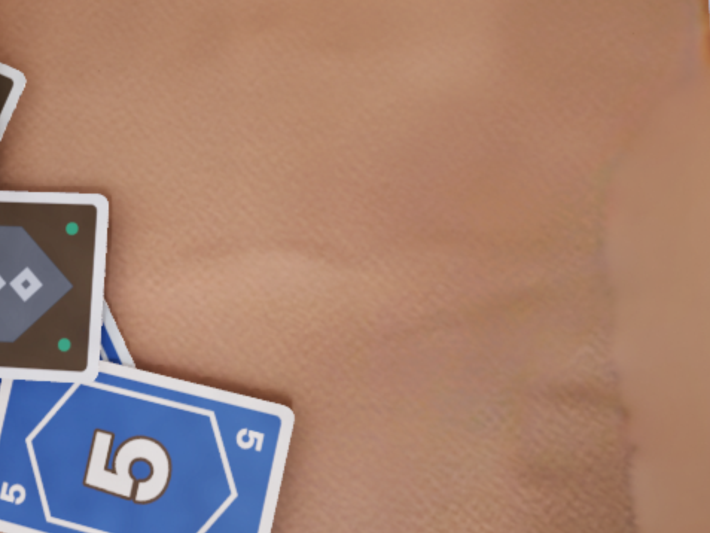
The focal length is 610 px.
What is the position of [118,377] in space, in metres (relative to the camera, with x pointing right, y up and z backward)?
(-0.069, -0.031, -0.162)

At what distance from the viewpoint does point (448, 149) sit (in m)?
0.179

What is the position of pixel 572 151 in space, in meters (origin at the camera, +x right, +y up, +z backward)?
(0.055, 0.033, -0.184)

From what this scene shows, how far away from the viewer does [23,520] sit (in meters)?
0.159

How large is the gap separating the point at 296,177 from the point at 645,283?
9.8 centimetres

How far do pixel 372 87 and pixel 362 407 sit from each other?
0.297ft

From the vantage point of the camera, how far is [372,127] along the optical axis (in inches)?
6.92

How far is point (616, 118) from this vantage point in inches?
7.31

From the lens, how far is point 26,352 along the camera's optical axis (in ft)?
0.513

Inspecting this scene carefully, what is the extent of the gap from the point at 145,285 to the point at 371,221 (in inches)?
2.66

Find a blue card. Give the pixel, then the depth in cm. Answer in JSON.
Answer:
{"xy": [103, 484], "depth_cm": 16.3}

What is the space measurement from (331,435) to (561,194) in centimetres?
9.2

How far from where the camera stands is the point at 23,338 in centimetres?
15.6

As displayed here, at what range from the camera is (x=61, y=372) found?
0.158 meters

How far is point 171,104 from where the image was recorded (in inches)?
6.58
